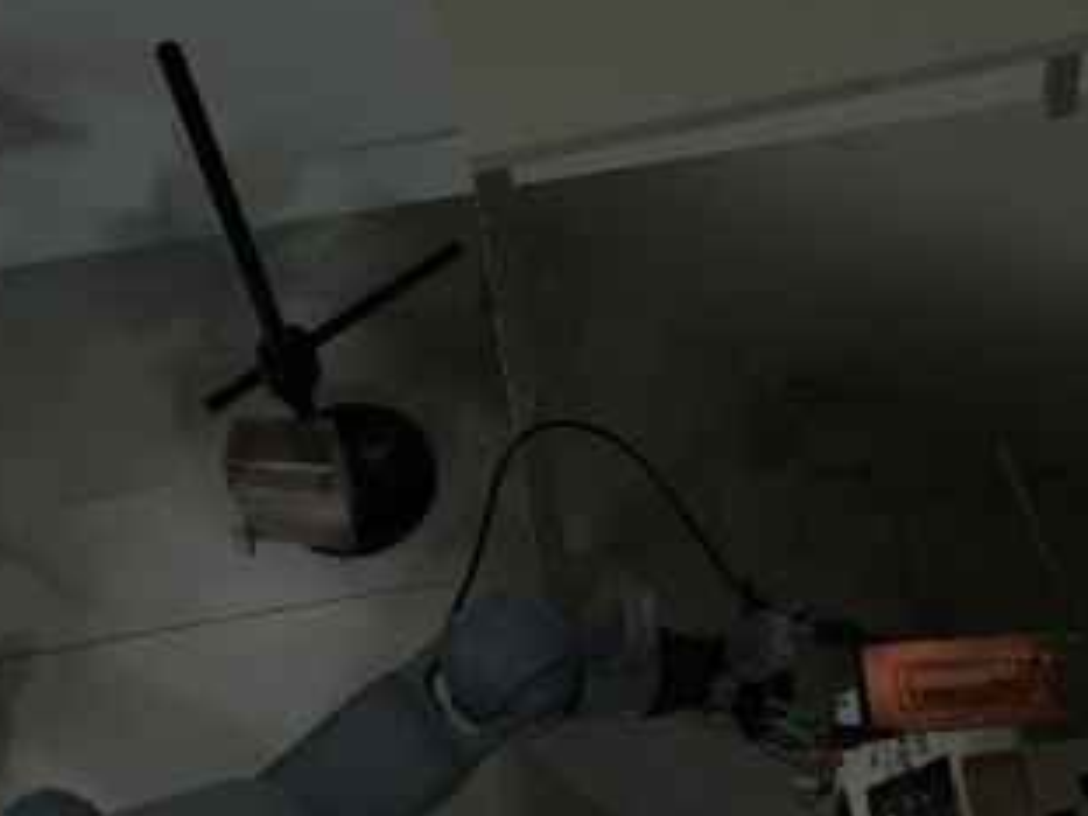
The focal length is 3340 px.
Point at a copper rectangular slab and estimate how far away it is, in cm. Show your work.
Pixel: (921, 670)
Edge pixels: (857, 692), (1056, 677)
Span in pixels = sqrt((1056 - 857)^2 + (692 - 677)^2) = 200 px
Real span ≈ 15.0 cm
Distance = focal length * real span / span in pixels = 3340 * 15.0 / 200 = 250.5 cm
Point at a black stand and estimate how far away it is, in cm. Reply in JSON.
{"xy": [383, 439], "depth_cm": 304.2}
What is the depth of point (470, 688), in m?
2.38
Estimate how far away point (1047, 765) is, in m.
2.42
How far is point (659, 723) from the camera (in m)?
2.63
